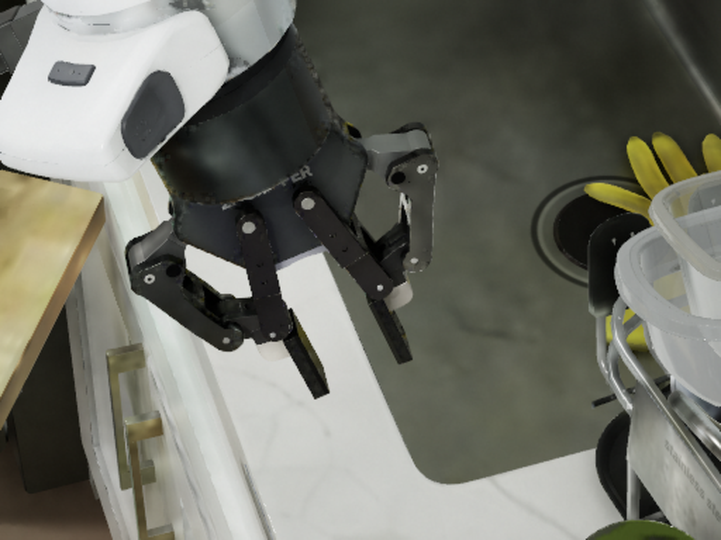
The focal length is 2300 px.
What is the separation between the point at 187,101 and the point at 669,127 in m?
0.96

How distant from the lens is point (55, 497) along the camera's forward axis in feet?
7.85

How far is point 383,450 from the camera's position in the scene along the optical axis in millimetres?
1229

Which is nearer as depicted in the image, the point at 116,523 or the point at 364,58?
the point at 364,58

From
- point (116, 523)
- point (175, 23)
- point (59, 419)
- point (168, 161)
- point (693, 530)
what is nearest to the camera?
point (175, 23)

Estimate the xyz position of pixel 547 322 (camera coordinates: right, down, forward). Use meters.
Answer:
(0.131, 0.037, 1.612)

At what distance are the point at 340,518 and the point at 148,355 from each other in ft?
1.51

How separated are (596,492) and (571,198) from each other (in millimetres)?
517

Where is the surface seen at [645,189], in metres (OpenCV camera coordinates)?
(0.209, -0.059, 1.688)

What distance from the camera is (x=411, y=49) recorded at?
5.944 ft

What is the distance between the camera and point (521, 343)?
159.8 cm

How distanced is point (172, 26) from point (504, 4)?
1.04 meters

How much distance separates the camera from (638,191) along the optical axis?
1701 mm

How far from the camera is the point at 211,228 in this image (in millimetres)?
928

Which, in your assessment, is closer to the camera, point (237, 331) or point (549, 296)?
point (237, 331)

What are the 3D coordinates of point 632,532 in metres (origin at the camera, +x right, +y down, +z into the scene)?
(0.128, 0.123, 1.079)

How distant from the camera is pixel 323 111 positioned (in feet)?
2.95

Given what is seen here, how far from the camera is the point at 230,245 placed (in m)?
0.93

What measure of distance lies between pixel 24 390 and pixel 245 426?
1.07 m

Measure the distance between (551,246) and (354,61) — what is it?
0.25m

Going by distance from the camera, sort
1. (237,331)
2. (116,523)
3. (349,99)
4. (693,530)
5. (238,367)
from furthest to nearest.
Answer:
(116,523) > (349,99) > (238,367) > (693,530) > (237,331)

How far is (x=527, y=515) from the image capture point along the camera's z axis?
1199 mm

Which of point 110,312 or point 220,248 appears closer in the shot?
point 220,248
